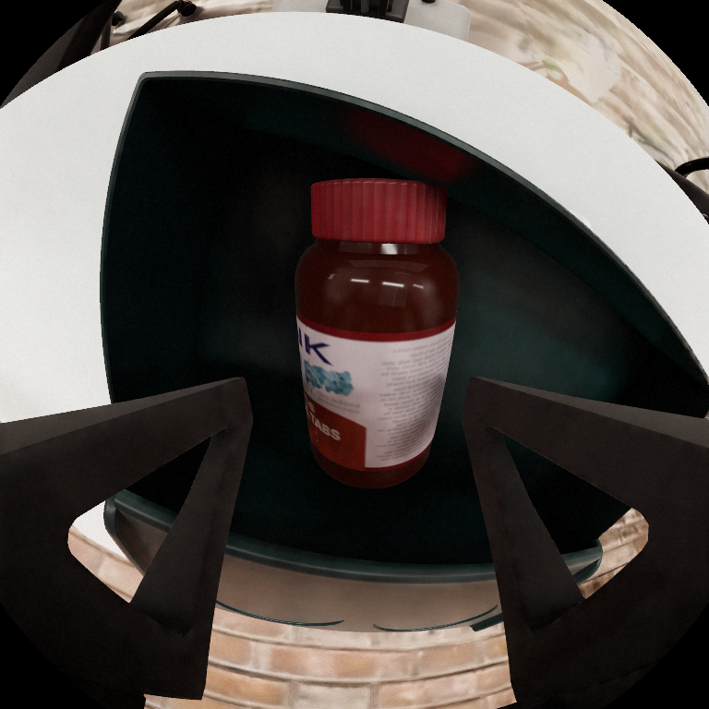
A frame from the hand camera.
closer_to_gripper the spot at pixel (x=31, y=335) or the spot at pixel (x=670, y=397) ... the spot at pixel (x=670, y=397)
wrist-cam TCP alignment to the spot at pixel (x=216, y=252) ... 5.1 centimetres to the left; 3.7 centimetres up
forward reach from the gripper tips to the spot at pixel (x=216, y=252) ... 3.8 centimetres
